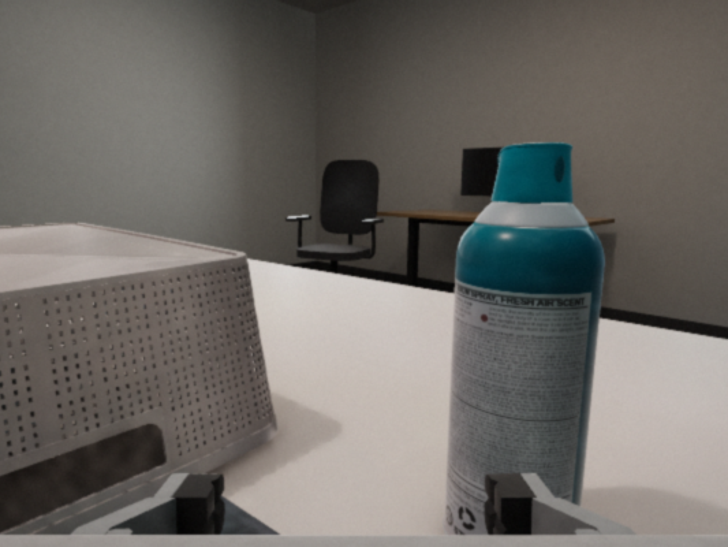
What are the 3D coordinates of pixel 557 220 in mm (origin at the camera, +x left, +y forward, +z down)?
(-80, 210, -22)

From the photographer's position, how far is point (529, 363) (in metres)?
0.21

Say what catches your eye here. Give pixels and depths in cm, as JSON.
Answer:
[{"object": "gray basket", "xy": [167, 286], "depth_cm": 28.4}]

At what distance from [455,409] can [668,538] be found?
140 millimetres

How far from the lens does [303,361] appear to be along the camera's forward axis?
20.09 inches

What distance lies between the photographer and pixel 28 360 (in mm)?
233

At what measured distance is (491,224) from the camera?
0.22 meters

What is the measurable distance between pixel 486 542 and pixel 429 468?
234 mm

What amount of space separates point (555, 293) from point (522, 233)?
0.03 metres

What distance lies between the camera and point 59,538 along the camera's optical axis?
0.332 feet

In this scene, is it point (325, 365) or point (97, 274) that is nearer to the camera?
point (97, 274)

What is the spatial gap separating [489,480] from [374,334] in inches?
18.14

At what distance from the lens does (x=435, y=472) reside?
0.32 meters

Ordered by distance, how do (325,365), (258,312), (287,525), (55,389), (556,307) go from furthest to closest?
(258,312) → (325,365) → (287,525) → (55,389) → (556,307)

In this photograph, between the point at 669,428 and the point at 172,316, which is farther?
the point at 669,428

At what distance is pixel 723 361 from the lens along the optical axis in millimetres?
531

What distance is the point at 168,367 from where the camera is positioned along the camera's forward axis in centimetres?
28.7

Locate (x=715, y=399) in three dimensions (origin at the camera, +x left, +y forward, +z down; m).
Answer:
(-0.299, 0.434, 0.108)
